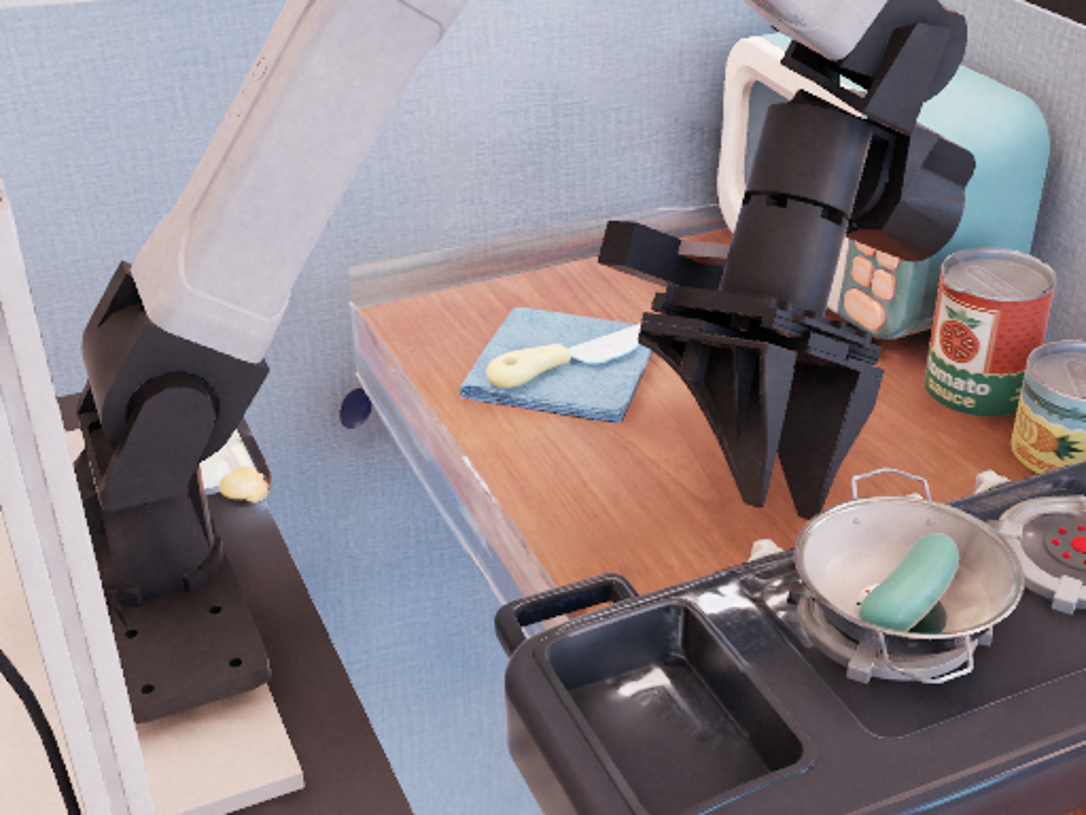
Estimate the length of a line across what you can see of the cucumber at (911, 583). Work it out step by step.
Actual size ≈ 2.2 cm
Endpoints: (894, 568), (933, 604)
Apparent size = √((933 - 894)² + (604 - 568)²) = 53 px
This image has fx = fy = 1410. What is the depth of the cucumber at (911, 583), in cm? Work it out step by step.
Depth = focal length · actual size / apparent size = 1410 · 2.2 / 53 = 58.5 cm
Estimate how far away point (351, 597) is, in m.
1.240
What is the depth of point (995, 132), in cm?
85.6
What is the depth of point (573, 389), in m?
0.867
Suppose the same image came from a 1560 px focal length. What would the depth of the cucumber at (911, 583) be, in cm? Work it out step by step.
Depth = focal length · actual size / apparent size = 1560 · 2.2 / 53 = 64.8 cm
